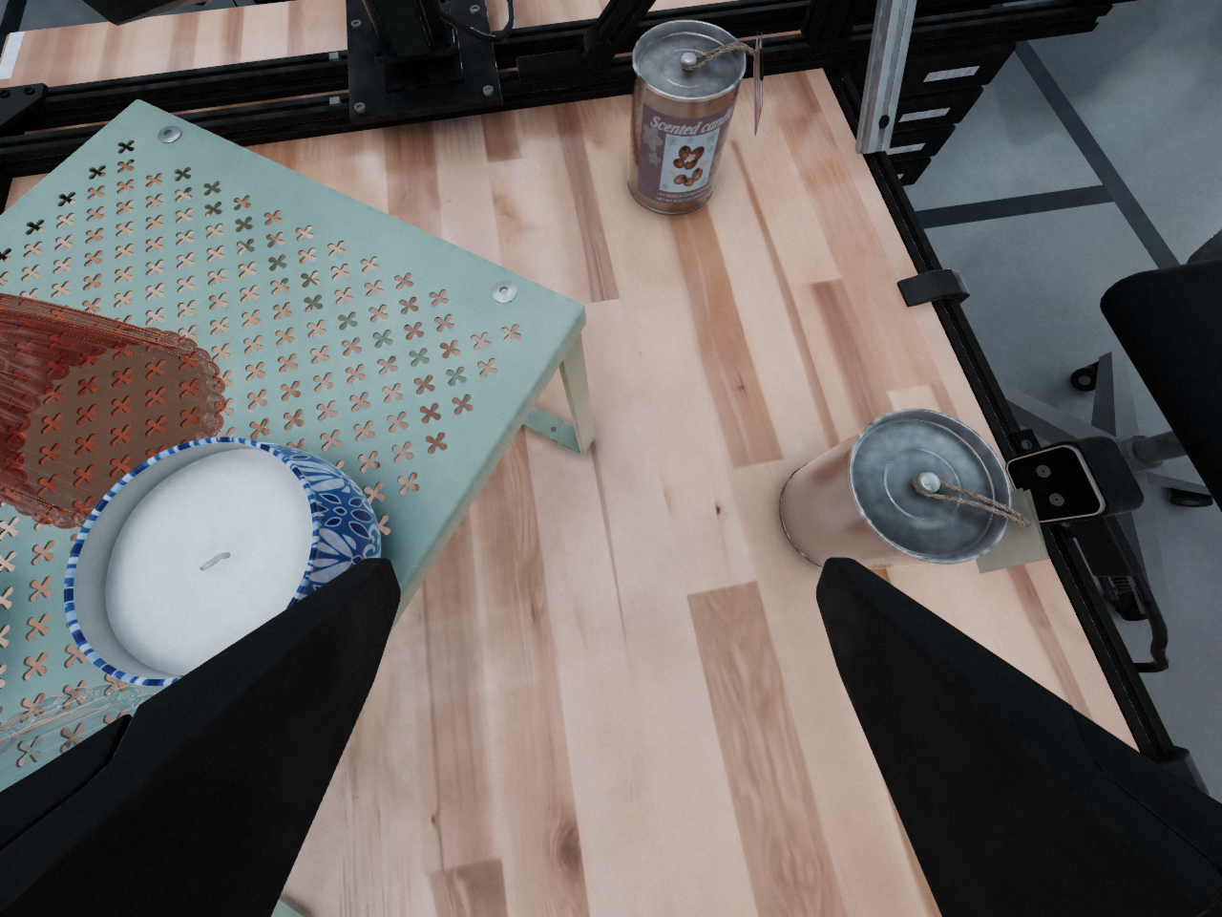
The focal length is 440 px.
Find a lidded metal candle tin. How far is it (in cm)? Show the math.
Pixel: (674, 178)
Edge pixels: (629, 139), (723, 149)
Size in pixels = sqrt((723 - 629)^2 + (149 - 139)^2) = 95 px
Actual size: about 7.1 cm
Distance from the camera = focal length * actual size / size in pixels = 440 * 7.1 / 95 = 32.9 cm
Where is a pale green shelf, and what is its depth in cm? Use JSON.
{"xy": [434, 267], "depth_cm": 16.9}
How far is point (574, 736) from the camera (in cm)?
25.7
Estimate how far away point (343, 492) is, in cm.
11.7
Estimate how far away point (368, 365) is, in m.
0.157
